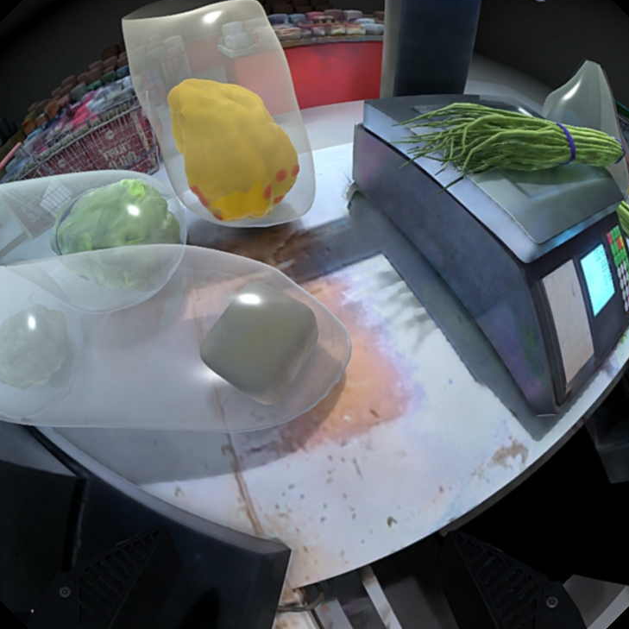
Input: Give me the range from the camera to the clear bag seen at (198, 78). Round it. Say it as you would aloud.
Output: twenty-four centimetres
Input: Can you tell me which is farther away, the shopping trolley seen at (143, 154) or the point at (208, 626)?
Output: the shopping trolley seen at (143, 154)
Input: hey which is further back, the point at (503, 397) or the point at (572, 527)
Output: the point at (572, 527)
